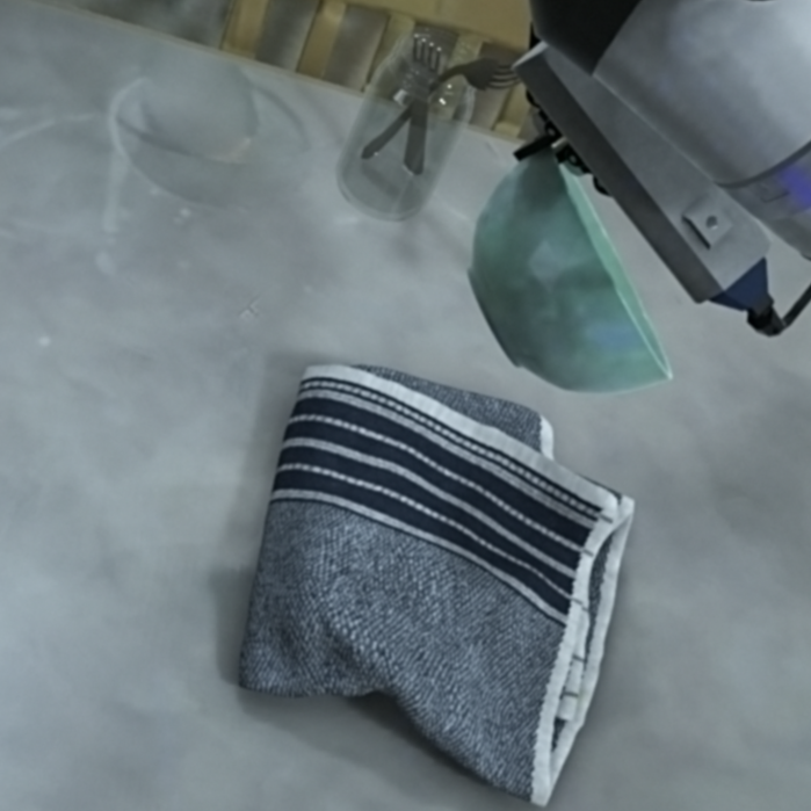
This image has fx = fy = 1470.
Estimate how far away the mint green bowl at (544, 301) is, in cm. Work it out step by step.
Actual size ≈ 12.9 cm
Edge pixels: (498, 182), (604, 394)
Size in pixels = √((604 − 498)² + (394 − 182)²) = 237 px
Distance = focal length × actual size / size in pixels = 1470 × 12.9 / 237 = 80.0 cm
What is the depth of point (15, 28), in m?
1.156
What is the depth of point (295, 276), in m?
1.069
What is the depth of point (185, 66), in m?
1.189
